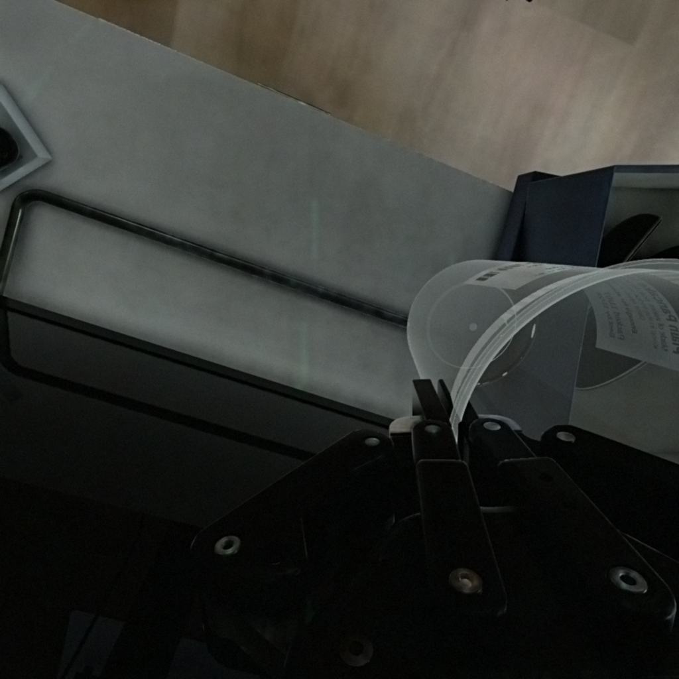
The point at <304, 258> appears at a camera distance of 44.1 centimeters.
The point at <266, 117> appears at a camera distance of 40.0 centimeters.
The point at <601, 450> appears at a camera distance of 11.0 centimeters.
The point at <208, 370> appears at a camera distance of 41.6 centimeters.
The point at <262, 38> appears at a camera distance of 88.4 centimeters.
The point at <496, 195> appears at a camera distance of 42.6 centimeters.
